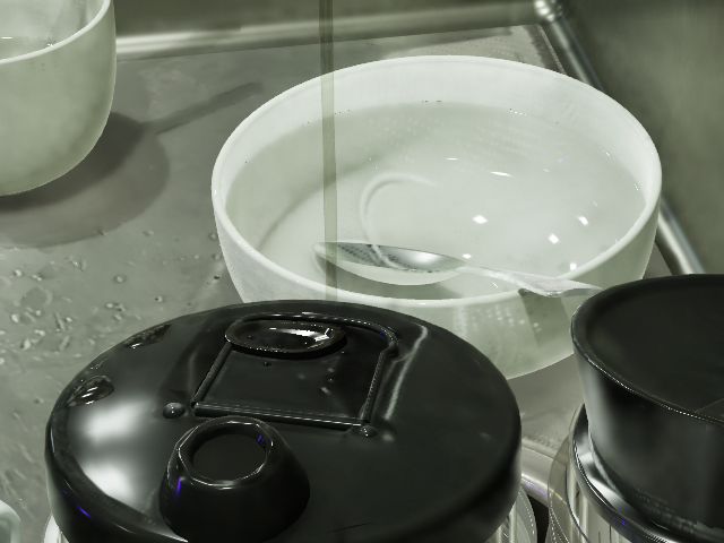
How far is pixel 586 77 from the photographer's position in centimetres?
99.5

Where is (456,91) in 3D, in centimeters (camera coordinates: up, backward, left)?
(7.1, -88.3, -3.7)

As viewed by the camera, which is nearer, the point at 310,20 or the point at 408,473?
the point at 408,473

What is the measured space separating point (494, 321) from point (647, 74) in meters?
0.21

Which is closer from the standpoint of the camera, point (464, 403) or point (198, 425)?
point (198, 425)

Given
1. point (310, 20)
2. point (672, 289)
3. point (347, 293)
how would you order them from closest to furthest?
1. point (672, 289)
2. point (347, 293)
3. point (310, 20)

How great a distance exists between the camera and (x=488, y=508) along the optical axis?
431 millimetres

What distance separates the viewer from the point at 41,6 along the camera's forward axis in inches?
37.87

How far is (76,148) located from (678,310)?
0.47 metres

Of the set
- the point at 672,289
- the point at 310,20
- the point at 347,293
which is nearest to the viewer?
the point at 672,289

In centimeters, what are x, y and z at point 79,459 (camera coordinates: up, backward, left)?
(-3.7, -43.7, 5.5)

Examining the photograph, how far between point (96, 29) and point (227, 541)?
1.668 ft

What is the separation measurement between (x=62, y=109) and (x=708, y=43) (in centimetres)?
25.6

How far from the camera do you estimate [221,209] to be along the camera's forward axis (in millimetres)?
797

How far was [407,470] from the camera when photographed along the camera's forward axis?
428 millimetres

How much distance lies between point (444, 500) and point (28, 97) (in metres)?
0.49

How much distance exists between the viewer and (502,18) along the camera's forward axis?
3.439 feet

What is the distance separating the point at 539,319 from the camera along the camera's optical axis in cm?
76.0

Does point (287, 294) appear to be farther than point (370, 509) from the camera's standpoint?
Yes

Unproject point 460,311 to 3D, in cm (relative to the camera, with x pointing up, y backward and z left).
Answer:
(-1.3, -74.9, -3.3)

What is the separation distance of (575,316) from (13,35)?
0.56 m

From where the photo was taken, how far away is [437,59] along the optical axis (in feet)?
2.88

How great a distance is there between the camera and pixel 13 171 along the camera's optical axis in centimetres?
89.8
